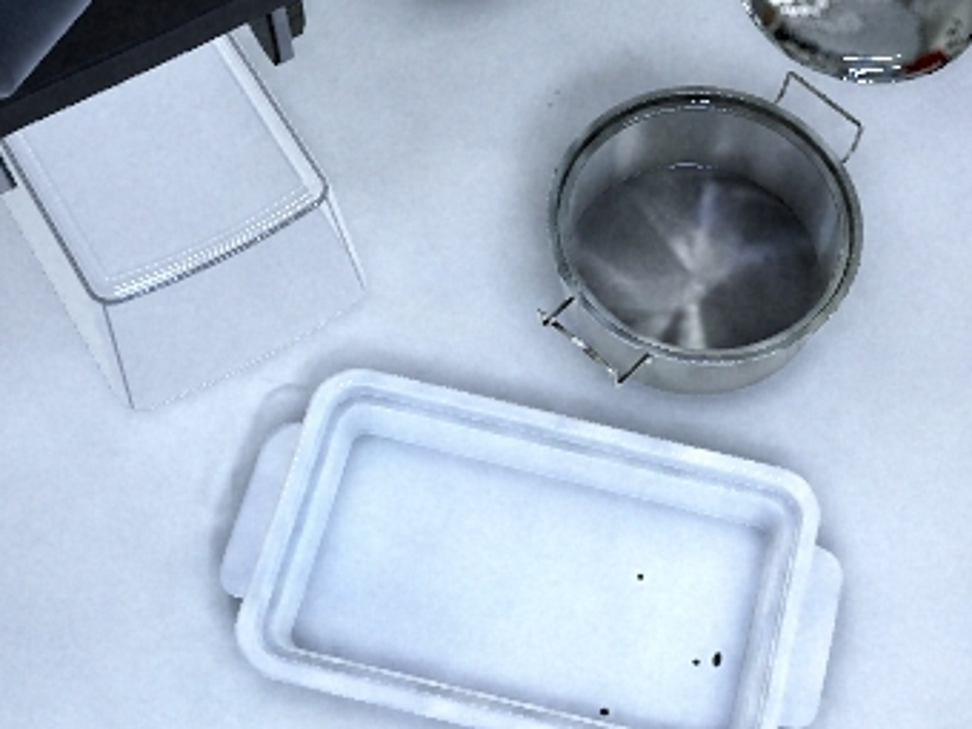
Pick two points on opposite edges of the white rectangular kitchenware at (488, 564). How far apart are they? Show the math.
Actual size ≈ 18.1 cm
Edge pixels: (240, 504), (828, 646)
Apparent size = √((828 - 240)² + (646 - 504)²) = 605 px
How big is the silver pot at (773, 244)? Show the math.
Actual size ≈ 10.0 cm
Edge pixels: (546, 232), (862, 232)
Apparent size = 862 - 546 = 316 px
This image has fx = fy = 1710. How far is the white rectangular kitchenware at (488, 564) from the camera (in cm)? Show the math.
Depth = focal length × actual size / apparent size = 1710 × 18.1 / 605 = 51.2 cm
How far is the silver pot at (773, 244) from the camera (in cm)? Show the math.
Depth = focal length × actual size / apparent size = 1710 × 10.0 / 316 = 54.1 cm
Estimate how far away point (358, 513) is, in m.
0.528
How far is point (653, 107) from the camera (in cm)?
55.5
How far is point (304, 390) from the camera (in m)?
0.545
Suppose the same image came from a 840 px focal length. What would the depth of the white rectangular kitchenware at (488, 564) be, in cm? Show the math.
Depth = focal length × actual size / apparent size = 840 × 18.1 / 605 = 25.1 cm
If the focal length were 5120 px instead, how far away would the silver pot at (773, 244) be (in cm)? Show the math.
Depth = focal length × actual size / apparent size = 5120 × 10.0 / 316 = 162.0 cm
